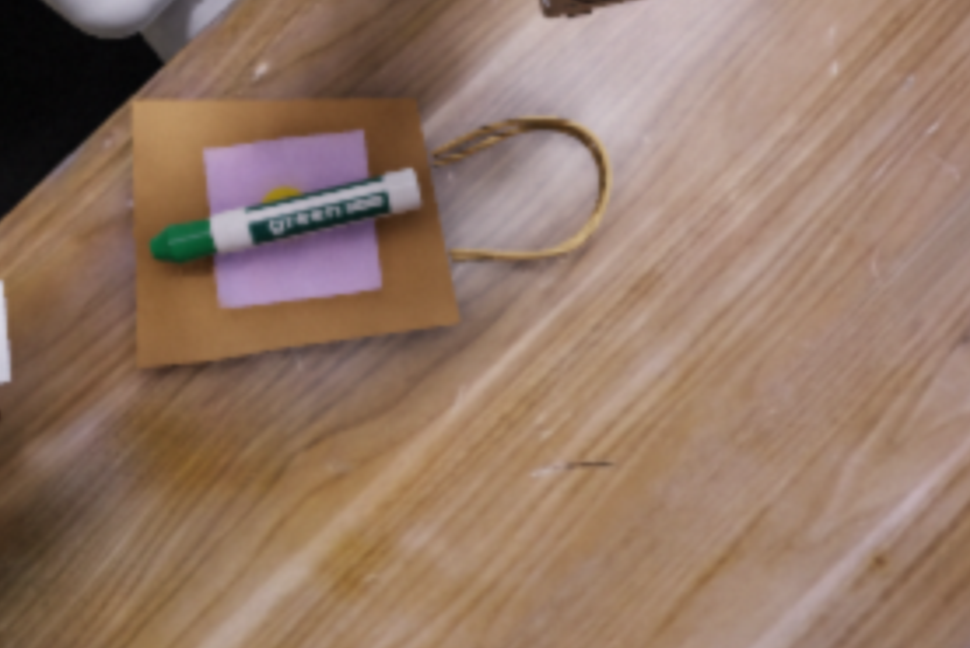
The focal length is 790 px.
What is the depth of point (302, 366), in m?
0.375
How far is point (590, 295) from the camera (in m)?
0.374
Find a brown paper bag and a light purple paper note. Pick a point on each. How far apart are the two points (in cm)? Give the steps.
Brown paper bag: pixel (166, 187), depth ~ 37.0 cm
Light purple paper note: pixel (341, 267), depth ~ 36.8 cm
Offset in the image plane ~ 9.0 cm
Depth offset = 37.0 - 36.8 = 0.2 cm
Straight-line distance = sqrt(offset in the image plane**2 + depth offset**2) = sqrt(9.0**2 + 0.2**2) = 9.0 cm
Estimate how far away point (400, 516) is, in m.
0.371
